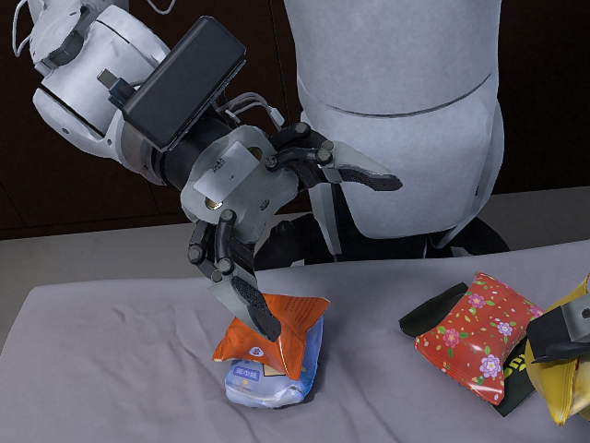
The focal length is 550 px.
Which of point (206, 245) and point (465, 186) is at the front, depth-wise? point (206, 245)
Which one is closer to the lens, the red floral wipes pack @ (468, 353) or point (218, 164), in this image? point (218, 164)
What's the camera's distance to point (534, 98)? around 162.1 cm
